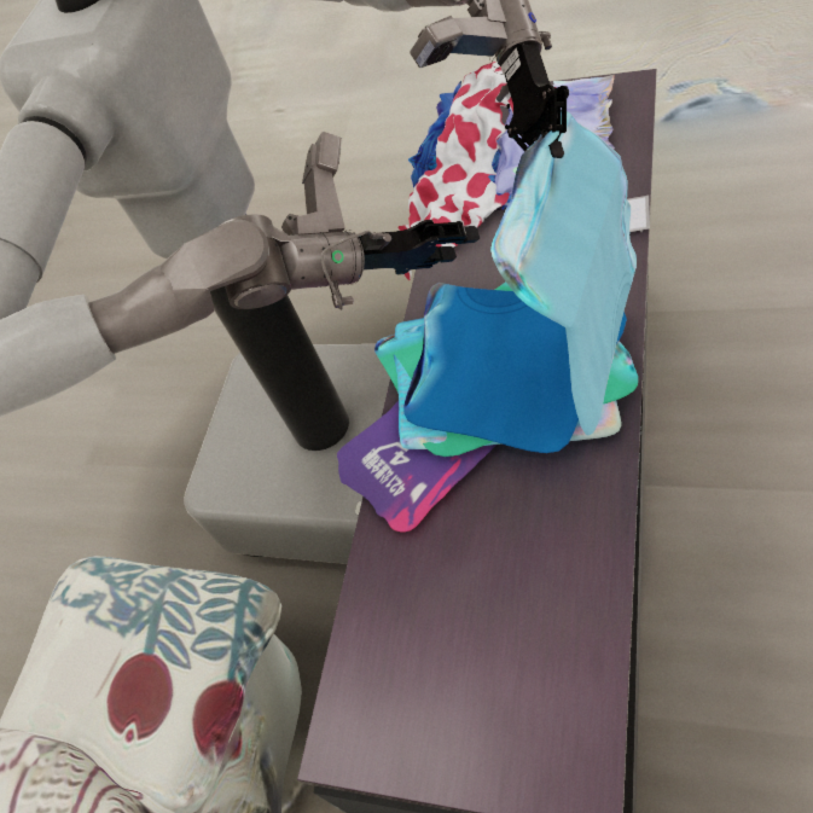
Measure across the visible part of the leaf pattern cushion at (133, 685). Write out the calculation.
Actual size: about 35.4 cm
Endpoints: (103, 762), (181, 569)
Size in the image = sqrt((181 - 103)^2 + (762 - 569)^2) = 208 px
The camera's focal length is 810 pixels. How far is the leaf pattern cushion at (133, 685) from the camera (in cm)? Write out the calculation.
Depth = focal length * actual size / size in the image = 810 * 35.4 / 208 = 137.9 cm
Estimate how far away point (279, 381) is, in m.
1.55
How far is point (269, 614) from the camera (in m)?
1.48
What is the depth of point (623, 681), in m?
1.00
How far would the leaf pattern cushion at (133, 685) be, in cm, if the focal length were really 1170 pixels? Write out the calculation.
Depth = focal length * actual size / size in the image = 1170 * 35.4 / 208 = 199.1 cm
